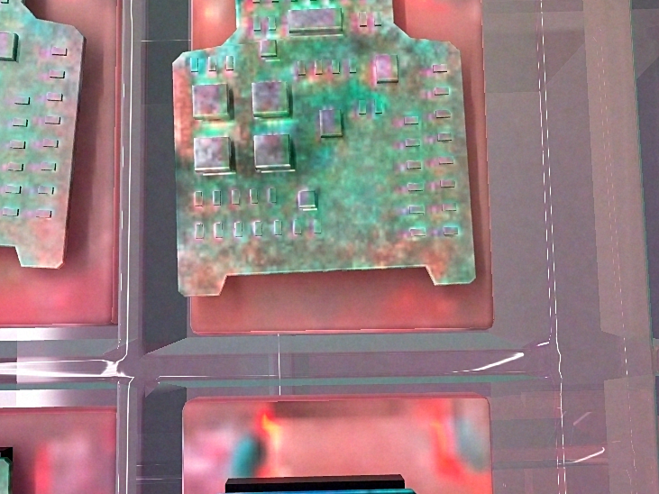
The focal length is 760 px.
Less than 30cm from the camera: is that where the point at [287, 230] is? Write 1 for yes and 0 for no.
1
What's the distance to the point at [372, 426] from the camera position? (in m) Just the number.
0.143
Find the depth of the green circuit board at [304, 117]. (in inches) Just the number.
5.6
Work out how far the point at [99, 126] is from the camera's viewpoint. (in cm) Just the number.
14.8
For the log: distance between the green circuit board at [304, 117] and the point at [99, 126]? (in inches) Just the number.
1.6
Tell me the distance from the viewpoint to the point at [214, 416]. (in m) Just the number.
0.143
